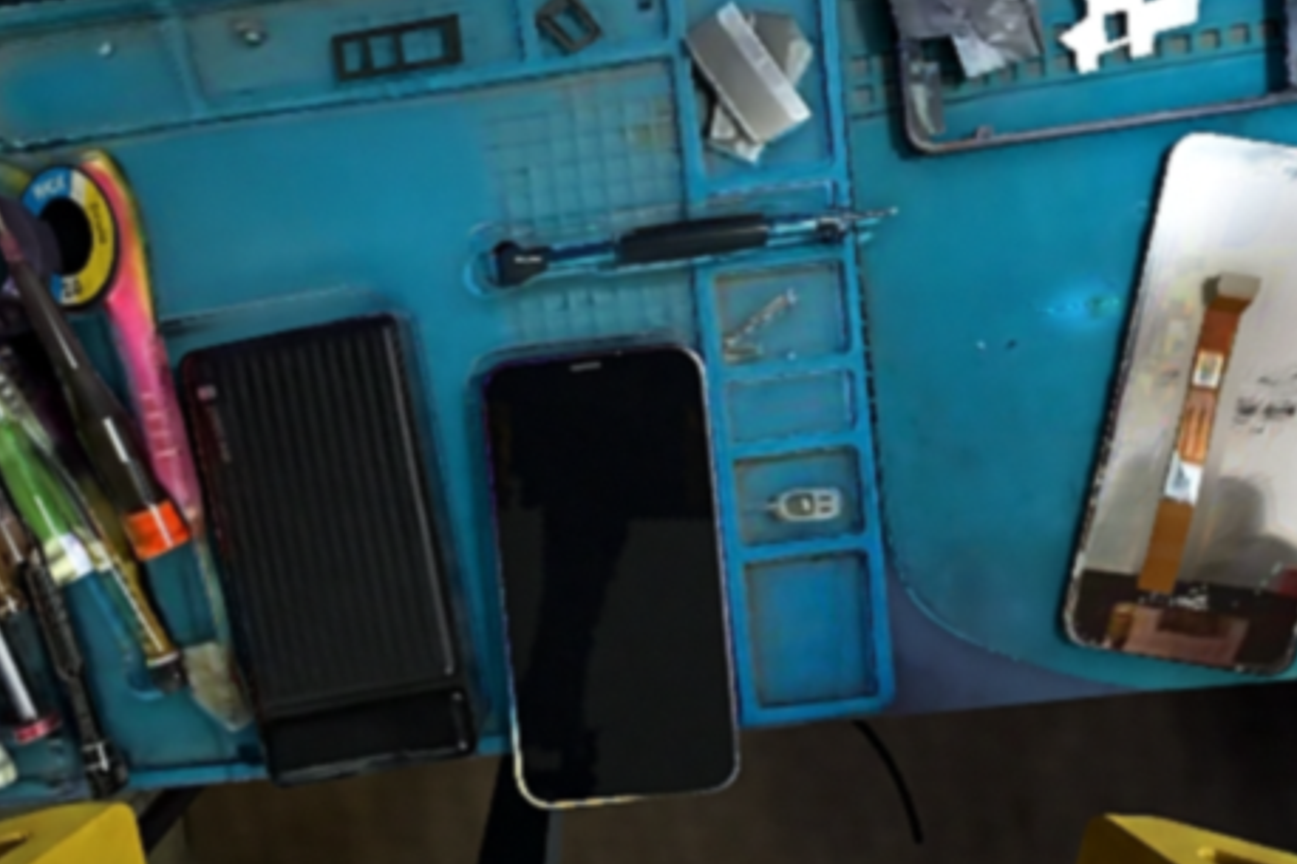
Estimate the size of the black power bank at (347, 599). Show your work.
Physical span ≈ 13.2 cm
Opposite edges: (291, 329), (384, 772)
Apparent span = √((384 − 291)² + (772 − 329)²) = 453 px
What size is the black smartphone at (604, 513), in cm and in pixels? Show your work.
Physical span ≈ 14.0 cm
Opposite edges: (589, 351), (631, 798)
Apparent span = √((631 − 589)² + (798 − 351)²) = 449 px
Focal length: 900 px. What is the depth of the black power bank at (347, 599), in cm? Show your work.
Depth = focal length × physical span / apparent span = 900 × 13.2 / 453 = 26.2 cm
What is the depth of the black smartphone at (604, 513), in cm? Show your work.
Depth = focal length × physical span / apparent span = 900 × 14.0 / 449 = 28.1 cm
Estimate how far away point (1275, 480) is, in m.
0.271
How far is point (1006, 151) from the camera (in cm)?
26.7
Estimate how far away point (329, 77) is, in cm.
27.0
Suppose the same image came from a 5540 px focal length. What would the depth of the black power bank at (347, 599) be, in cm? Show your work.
Depth = focal length × physical span / apparent span = 5540 × 13.2 / 453 = 161.4 cm
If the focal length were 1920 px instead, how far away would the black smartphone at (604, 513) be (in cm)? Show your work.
Depth = focal length × physical span / apparent span = 1920 × 14.0 / 449 = 59.9 cm
